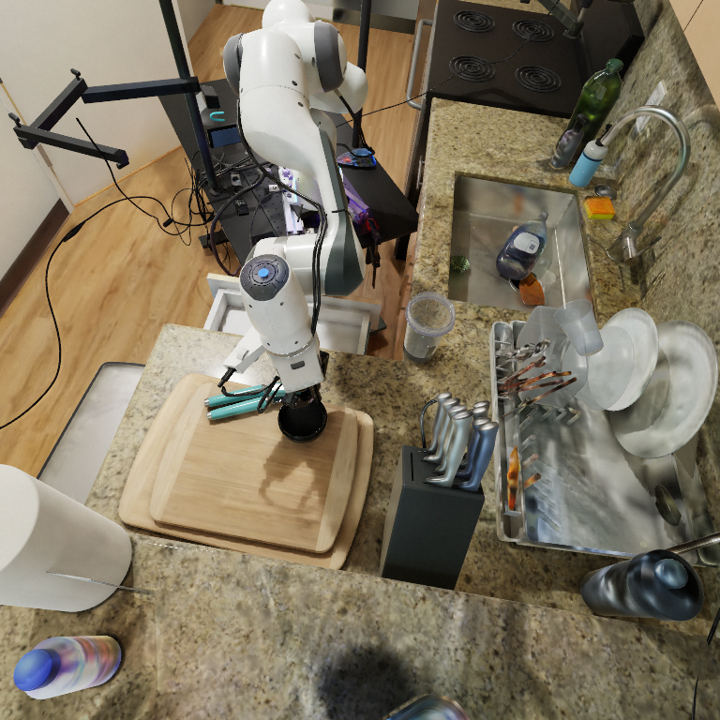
Question: Tell me the distance from the viewpoint to the knife at pixel (454, 451).
Answer: 66.6 centimetres

Question: distance from camera to the dark tumbler at pixel (681, 586)?
Answer: 63.5 centimetres

Question: Compute the depth of the black round lid at pixel (302, 425) in camera coordinates.
Answer: 89.7 centimetres

Question: At what distance from the camera does the surface at (352, 637) appear?
Answer: 67.7 centimetres

Question: What's the depth of the surface at (687, 328) in this frame?
Answer: 83.2 centimetres

Question: Which has the larger distance to the camera, the surface at (259, 261) or the surface at (368, 8)?
Answer: The surface at (368, 8)

Question: What distance is the surface at (151, 483) from the camera at?
Answer: 86.1 centimetres

Question: Compared with the surface at (217, 328), is the surface at (275, 186) farther from the camera?
Answer: Yes

